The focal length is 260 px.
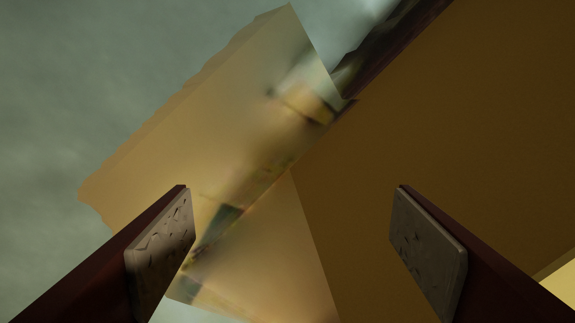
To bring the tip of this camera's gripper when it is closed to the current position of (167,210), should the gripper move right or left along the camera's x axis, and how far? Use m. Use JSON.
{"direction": "left", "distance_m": 0.039}

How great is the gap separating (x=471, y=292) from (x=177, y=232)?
8.2 centimetres

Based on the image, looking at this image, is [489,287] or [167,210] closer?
[489,287]

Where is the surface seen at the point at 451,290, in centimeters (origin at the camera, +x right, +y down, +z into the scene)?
(4.0, 3.1, 6.5)

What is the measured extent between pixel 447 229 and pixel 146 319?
82mm

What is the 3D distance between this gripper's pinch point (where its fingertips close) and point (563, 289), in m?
0.326

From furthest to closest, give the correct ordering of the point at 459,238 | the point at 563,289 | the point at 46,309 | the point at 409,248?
the point at 563,289 > the point at 409,248 > the point at 459,238 > the point at 46,309

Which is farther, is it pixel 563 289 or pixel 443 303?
pixel 563 289

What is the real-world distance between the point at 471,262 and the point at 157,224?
80mm

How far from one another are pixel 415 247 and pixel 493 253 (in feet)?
0.079

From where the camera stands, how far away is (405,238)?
0.290ft

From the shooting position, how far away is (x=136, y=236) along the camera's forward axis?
67 mm

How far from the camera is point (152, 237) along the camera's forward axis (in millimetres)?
70

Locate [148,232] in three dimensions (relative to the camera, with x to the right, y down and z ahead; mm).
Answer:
(-36, 19, 69)

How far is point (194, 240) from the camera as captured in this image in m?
0.103

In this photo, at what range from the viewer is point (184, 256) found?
92 mm

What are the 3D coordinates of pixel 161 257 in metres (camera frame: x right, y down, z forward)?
(-0.036, 0.027, 0.075)

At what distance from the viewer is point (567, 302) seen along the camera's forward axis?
26.6cm

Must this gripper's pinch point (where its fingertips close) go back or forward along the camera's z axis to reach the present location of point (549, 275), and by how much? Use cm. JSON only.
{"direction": "forward", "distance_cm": 14.5}

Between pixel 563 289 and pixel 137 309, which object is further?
pixel 563 289

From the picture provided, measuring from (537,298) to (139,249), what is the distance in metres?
0.083

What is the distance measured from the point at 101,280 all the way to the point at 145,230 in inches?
0.67

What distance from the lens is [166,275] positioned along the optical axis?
78 millimetres

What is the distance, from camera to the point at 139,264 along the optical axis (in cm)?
6.4

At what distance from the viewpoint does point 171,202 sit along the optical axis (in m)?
0.086

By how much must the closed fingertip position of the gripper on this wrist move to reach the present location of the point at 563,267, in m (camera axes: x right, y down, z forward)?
(0.254, 0.078, 0.143)

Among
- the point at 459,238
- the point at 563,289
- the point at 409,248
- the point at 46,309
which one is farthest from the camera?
the point at 563,289
